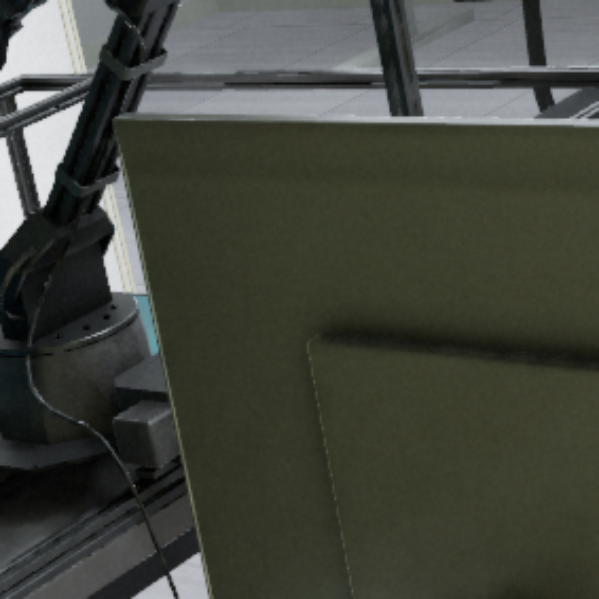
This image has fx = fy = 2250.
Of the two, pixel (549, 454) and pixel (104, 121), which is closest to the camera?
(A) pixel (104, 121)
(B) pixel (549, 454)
B
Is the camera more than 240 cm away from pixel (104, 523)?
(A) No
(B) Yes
A
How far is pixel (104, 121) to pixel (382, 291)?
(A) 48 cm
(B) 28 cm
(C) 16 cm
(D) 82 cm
A
